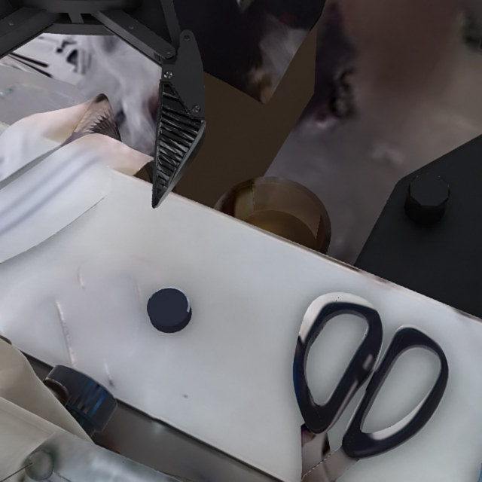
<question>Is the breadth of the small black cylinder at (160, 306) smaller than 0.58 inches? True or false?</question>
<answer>False</answer>
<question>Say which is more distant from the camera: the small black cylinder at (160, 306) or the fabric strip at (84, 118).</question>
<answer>The fabric strip</answer>
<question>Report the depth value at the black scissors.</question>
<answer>19.4 inches</answer>
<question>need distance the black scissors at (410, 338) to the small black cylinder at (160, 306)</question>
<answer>5.8 inches</answer>
